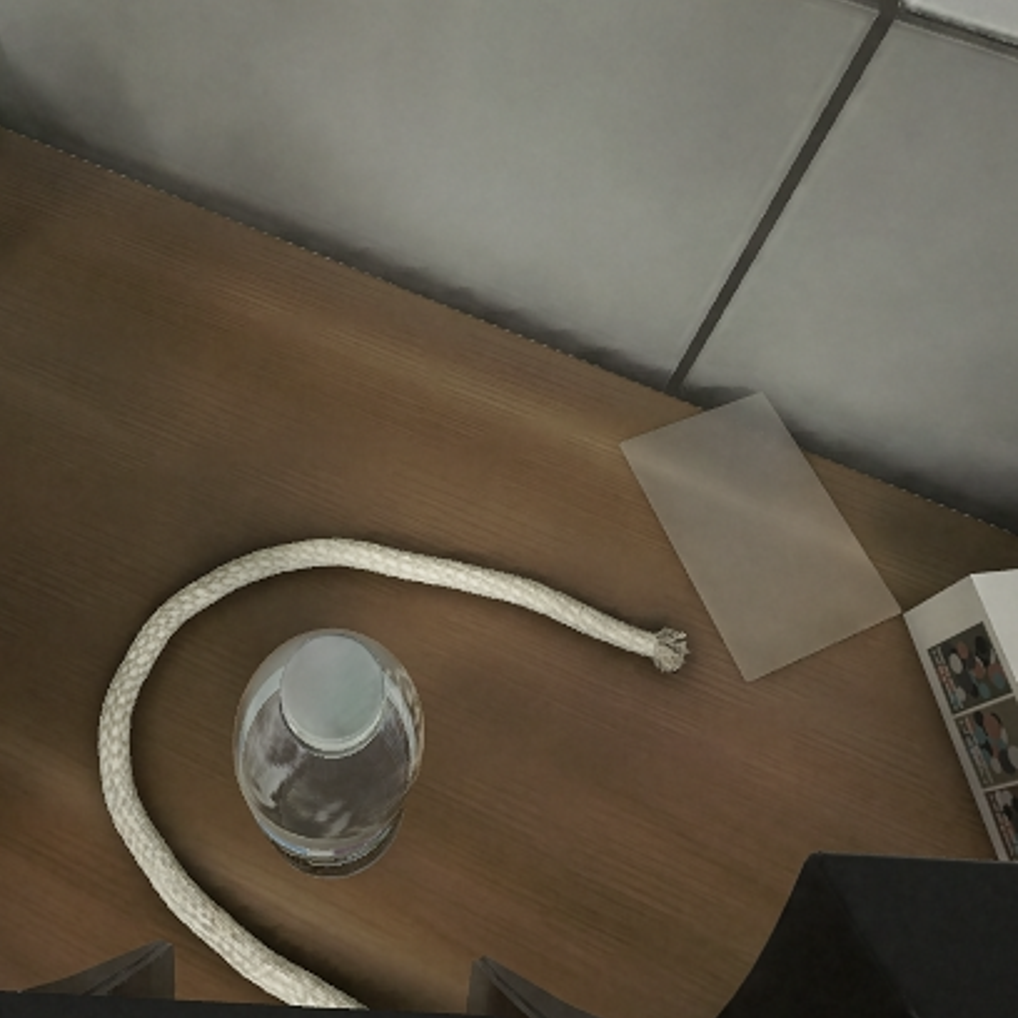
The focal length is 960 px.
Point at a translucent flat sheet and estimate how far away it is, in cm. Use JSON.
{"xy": [762, 490], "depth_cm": 50.8}
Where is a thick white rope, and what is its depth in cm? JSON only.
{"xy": [138, 829], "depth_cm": 40.7}
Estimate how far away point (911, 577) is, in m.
0.49
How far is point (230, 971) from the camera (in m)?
0.39
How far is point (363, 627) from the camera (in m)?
0.47
